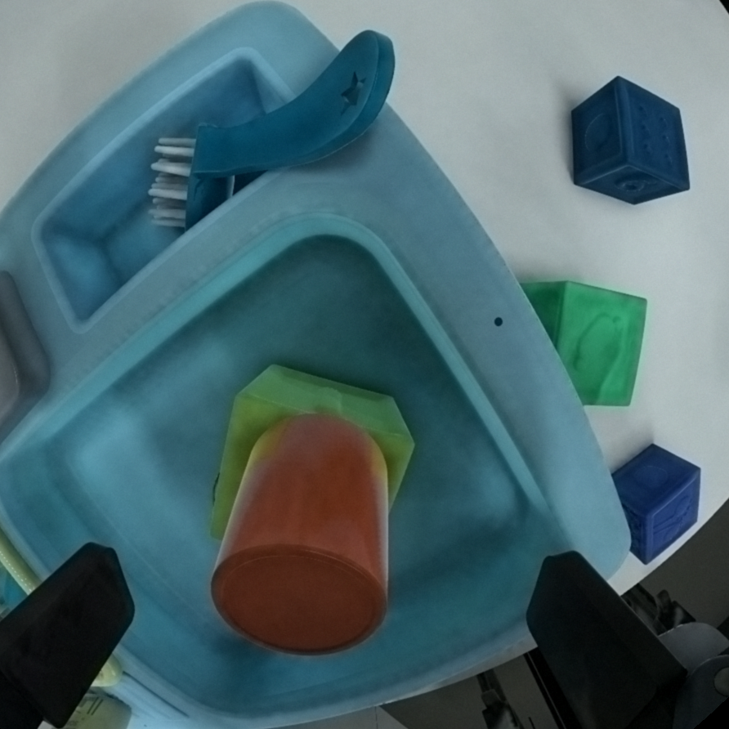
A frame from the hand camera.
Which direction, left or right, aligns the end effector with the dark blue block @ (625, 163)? Right.
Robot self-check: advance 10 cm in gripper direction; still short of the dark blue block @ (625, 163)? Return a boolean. False
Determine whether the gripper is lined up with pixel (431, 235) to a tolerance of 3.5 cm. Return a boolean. False
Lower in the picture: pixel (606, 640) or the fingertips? Pixel (606, 640).
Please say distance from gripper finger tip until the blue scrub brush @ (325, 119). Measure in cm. 11 cm.
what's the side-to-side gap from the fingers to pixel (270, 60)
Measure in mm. Left by 19 mm.
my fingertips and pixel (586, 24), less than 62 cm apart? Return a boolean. True
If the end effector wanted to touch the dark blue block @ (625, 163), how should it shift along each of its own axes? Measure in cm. Right by 14 cm, up by 13 cm and forward by 8 cm.
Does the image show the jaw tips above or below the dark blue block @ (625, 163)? Below.
